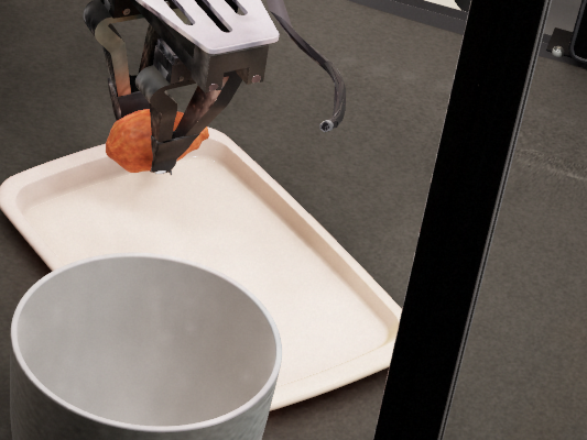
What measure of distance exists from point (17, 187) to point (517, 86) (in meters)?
0.693

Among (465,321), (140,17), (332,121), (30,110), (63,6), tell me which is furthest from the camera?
(63,6)

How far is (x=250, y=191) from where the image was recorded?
136.9 cm

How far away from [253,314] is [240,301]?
0.034 feet

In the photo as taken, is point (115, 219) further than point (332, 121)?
Yes

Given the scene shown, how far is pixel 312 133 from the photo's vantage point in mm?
1427

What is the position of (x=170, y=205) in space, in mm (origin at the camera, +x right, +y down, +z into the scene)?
(-69, -8, 1349)

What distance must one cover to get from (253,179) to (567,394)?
224mm

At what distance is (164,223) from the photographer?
1335 millimetres

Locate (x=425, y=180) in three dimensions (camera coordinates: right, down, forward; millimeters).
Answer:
(77, -23, 1405)

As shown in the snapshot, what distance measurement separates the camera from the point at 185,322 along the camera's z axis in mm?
1157

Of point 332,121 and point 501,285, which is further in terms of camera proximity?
point 501,285

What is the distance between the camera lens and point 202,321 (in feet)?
3.781

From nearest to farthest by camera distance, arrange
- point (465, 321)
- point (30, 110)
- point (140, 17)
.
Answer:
1. point (465, 321)
2. point (140, 17)
3. point (30, 110)

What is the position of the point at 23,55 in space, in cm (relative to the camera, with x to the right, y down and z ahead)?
(-16.2, -9.9, 145.0)

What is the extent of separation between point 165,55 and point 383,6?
0.344 m

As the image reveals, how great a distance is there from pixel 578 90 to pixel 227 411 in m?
0.437

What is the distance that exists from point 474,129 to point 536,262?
680mm

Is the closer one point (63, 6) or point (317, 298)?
point (317, 298)

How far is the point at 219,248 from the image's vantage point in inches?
52.16

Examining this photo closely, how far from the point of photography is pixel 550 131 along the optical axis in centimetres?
146.3

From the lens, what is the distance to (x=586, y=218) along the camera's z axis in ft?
4.586

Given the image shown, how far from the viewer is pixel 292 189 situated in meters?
1.381
